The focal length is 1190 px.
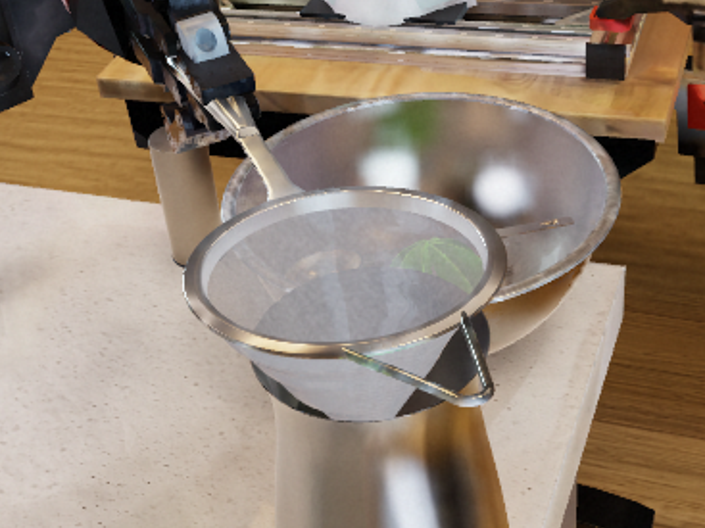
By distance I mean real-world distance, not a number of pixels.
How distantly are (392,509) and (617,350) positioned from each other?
1649mm

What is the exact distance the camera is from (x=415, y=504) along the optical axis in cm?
37.7

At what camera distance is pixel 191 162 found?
25.66 inches

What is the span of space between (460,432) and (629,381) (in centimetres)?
159.1

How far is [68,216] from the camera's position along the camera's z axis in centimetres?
75.3

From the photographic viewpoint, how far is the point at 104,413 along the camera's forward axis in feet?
1.970

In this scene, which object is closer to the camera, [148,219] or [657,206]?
[148,219]

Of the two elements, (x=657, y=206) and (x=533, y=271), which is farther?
(x=657, y=206)

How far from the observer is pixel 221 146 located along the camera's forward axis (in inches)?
51.02

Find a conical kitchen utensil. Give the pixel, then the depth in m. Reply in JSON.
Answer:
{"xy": [279, 294], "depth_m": 0.395}

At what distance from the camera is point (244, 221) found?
38.9 cm

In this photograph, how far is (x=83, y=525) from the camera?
1.775ft

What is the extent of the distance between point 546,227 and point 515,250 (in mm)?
44

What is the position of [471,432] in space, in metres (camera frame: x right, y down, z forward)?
(0.038, 0.054, 0.383)

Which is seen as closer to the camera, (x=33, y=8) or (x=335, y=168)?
(x=33, y=8)

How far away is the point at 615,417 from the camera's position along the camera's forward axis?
6.059 ft

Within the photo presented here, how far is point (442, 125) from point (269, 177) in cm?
28.6

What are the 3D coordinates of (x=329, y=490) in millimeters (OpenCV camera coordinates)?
(-7, 72, 378)
